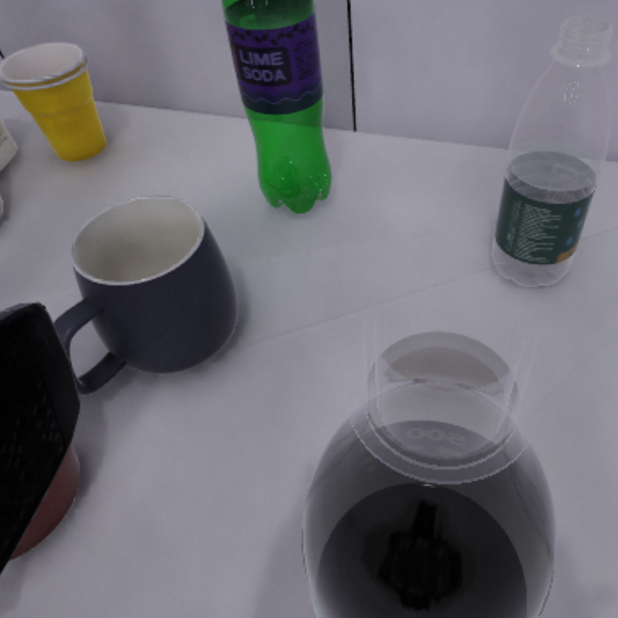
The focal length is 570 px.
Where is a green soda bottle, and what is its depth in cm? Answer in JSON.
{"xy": [299, 157], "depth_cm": 43.6}
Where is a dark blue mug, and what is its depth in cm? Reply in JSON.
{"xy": [142, 309], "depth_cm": 32.2}
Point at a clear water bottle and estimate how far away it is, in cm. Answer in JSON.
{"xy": [545, 163], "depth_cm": 33.5}
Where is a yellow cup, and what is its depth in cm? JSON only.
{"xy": [49, 59], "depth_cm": 53.1}
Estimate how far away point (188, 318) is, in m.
0.338
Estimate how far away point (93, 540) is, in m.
0.305
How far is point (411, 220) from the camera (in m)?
0.471
